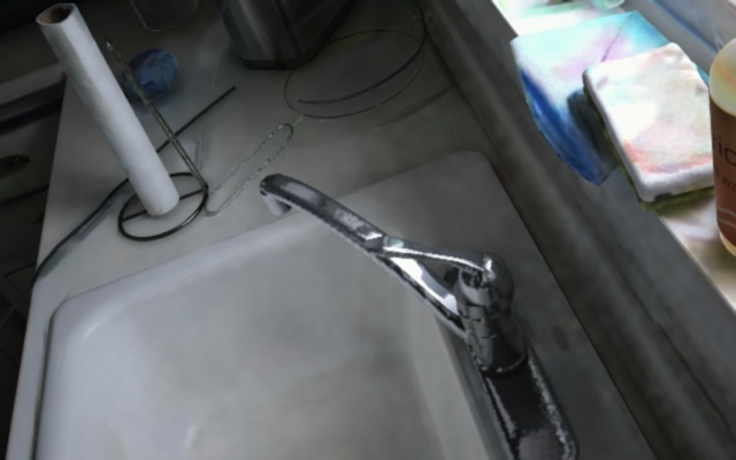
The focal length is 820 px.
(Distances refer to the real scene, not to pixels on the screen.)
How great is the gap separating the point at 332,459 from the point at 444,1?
599mm

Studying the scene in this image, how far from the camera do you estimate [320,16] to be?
4.120 ft

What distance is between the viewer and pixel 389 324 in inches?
39.16

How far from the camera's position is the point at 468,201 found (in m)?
0.91

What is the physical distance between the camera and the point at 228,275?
3.167 feet

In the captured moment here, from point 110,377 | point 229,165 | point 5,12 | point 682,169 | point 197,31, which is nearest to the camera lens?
point 682,169

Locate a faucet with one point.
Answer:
[477, 282]

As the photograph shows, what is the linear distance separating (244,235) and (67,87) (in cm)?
64.3

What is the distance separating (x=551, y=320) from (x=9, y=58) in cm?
128.5

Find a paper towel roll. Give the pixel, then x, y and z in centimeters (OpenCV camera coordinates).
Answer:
[123,120], at (-29.2, -13.1, 98.0)

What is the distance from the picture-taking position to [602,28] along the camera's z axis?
2.021 feet

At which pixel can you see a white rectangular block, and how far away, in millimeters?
[643, 109], 504 millimeters

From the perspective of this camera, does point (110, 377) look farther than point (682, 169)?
Yes

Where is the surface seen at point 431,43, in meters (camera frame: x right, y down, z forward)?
(0.093, -0.271, 1.193)

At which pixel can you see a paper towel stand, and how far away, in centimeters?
(204, 184), 109.6 centimeters

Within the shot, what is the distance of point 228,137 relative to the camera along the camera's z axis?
117.2cm

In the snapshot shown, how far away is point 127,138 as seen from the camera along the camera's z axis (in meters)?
0.99

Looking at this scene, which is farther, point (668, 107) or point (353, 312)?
point (353, 312)

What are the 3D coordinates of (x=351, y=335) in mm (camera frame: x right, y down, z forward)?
(-21, 131, 1025)

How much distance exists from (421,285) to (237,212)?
0.38 meters

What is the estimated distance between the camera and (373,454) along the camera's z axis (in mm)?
949
